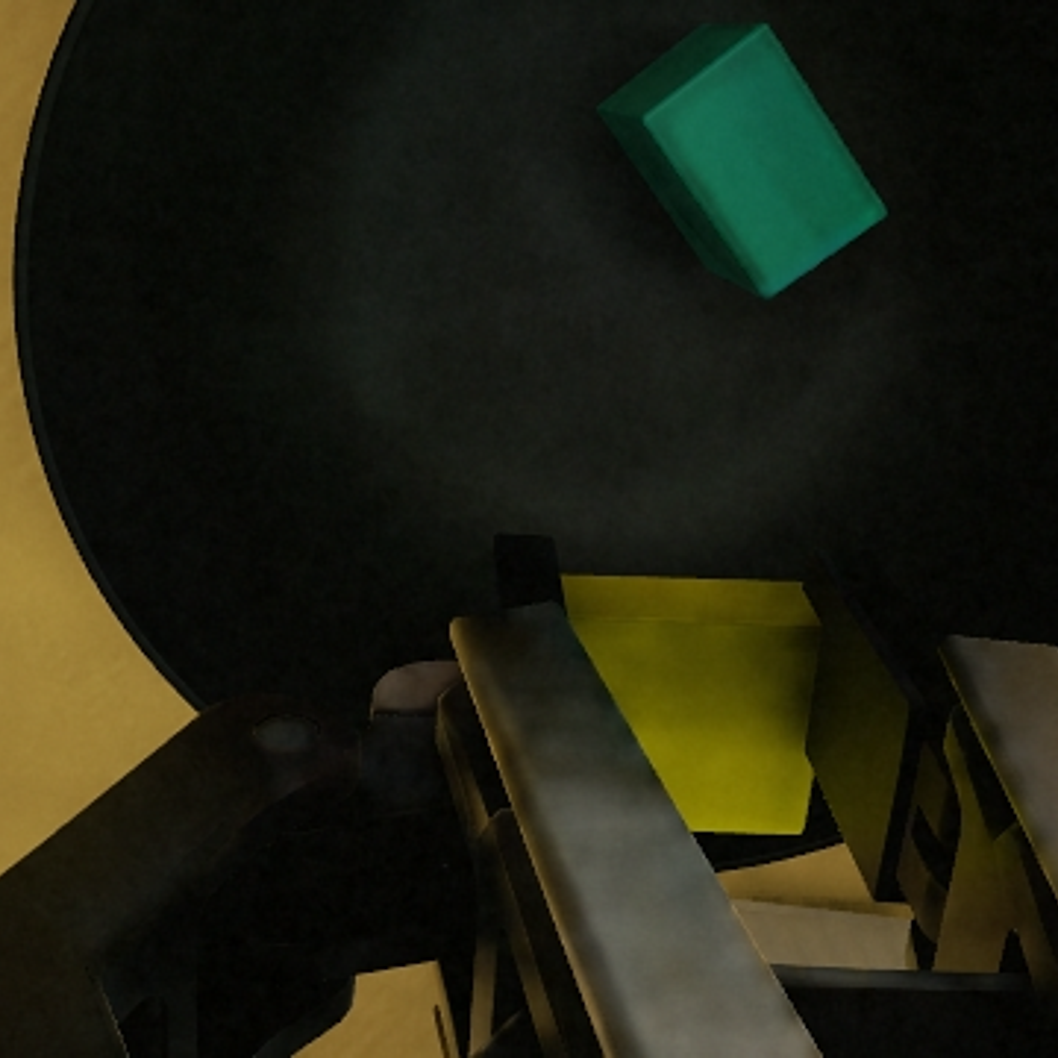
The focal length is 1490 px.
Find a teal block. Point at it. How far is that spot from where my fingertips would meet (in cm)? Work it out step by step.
Where the fingertips would meet: at (675, 623), depth ≈ 17.1 cm
Teal block: at (709, 89), depth ≈ 21.5 cm
Ahead = object depth − fingertip depth = 21.5 − 17.1 = 4.4 cm
Right of the fingertips ≈ 1.4 cm
Down from the fingertips ≈ -7.4 cm
Straight-line distance = √(ahead² + right² + down²) = √(4.4² + 1.4² + (-7.4)²) = 8.7 cm
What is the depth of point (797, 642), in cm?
16.0
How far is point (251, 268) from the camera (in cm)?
25.1
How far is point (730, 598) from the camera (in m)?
0.165
